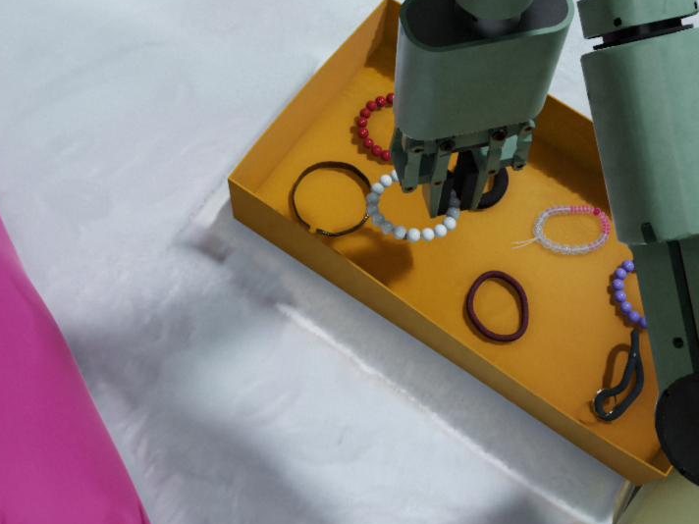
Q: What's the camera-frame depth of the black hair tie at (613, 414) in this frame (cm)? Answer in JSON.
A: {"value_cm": 88}
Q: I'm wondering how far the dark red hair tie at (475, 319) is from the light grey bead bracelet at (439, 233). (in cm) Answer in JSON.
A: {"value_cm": 9}
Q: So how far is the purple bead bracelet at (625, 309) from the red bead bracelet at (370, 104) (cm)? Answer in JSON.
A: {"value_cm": 25}
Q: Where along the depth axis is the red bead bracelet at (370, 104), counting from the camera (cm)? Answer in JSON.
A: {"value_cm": 97}
